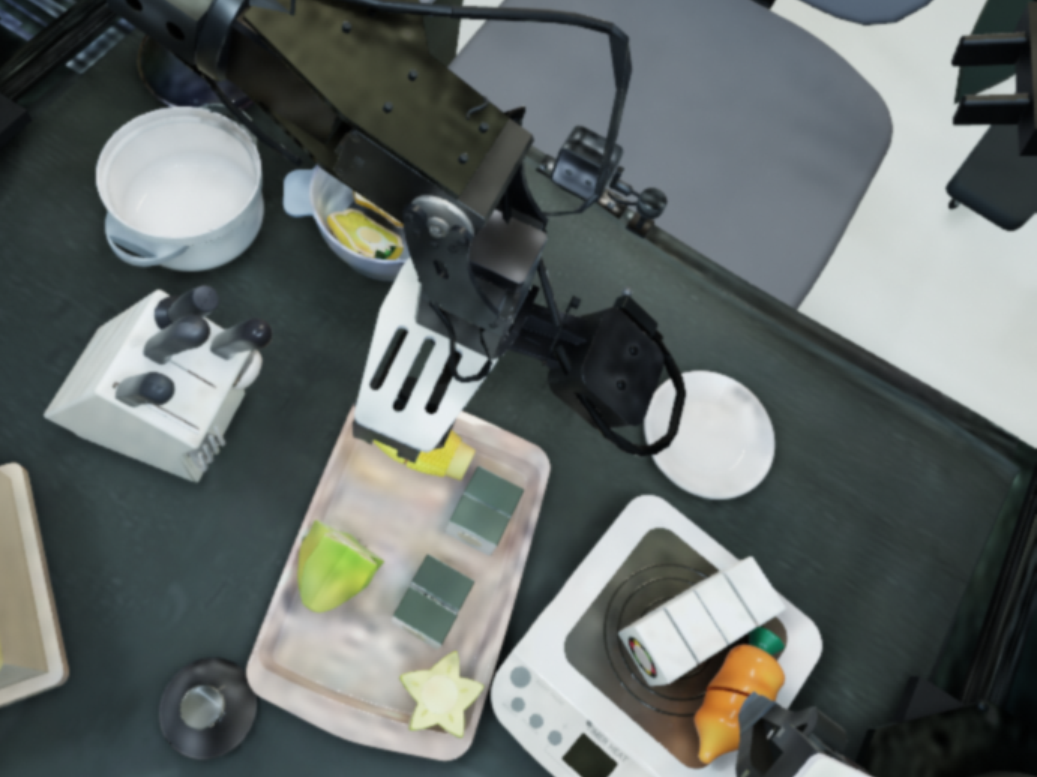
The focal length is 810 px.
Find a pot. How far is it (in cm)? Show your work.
Position in the image: (174, 201)
Opposite edges: (173, 108), (187, 271)
Apparent span = √((187 - 173)² + (271 - 108)²) = 164 px
Actual span ≈ 12.3 cm
Depth = focal length × actual span / apparent span = 810 × 12.3 / 164 = 60.8 cm
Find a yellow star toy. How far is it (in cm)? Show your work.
Position in the image: (450, 701)
Opposite edges: (415, 701), (481, 690)
Apparent span = √((481 - 415)² + (701 - 690)²) = 67 px
Actual span ≈ 4.1 cm
Depth = focal length × actual span / apparent span = 810 × 4.1 / 67 = 49.6 cm
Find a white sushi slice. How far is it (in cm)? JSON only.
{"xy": [704, 636], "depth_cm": 48.2}
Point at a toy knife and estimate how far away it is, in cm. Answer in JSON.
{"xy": [224, 348], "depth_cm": 46.0}
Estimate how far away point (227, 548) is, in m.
0.55
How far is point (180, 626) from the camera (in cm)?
52.3
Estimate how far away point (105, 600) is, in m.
0.52
